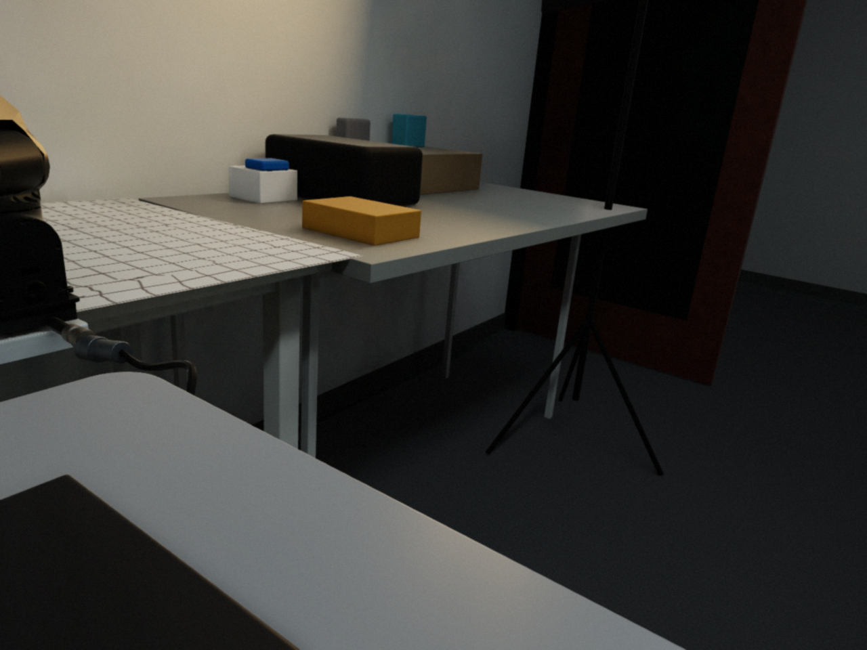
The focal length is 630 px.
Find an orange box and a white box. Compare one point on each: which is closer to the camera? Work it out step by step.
Orange box: pixel (335, 219), depth ~ 112.6 cm
White box: pixel (268, 190), depth ~ 141.0 cm
Depths: 112.6 < 141.0
Answer: orange box
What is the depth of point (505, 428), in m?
1.910
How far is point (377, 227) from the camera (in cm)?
108.0
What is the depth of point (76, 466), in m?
0.296
